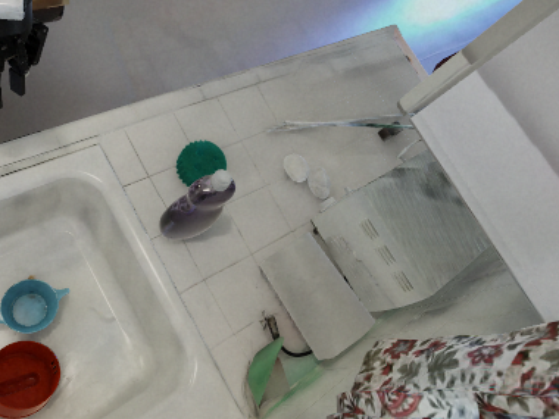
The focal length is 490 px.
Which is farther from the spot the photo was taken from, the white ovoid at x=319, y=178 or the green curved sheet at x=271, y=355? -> white ovoid
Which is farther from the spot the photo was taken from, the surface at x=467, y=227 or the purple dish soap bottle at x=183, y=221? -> surface at x=467, y=227
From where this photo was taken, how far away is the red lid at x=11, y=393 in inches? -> 34.0
